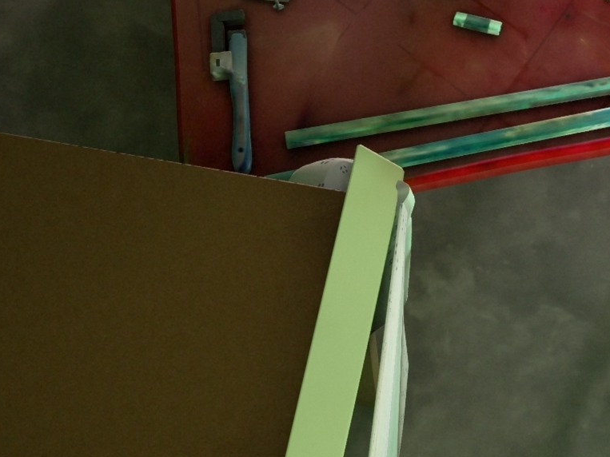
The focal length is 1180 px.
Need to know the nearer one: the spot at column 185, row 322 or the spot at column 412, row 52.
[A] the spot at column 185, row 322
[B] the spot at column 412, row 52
A
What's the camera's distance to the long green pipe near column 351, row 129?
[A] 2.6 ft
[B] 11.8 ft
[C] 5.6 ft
C
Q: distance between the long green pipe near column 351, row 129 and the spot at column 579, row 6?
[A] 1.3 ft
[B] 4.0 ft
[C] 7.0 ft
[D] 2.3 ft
A
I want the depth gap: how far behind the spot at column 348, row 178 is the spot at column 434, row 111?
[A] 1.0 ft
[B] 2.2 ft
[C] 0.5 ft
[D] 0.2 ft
A
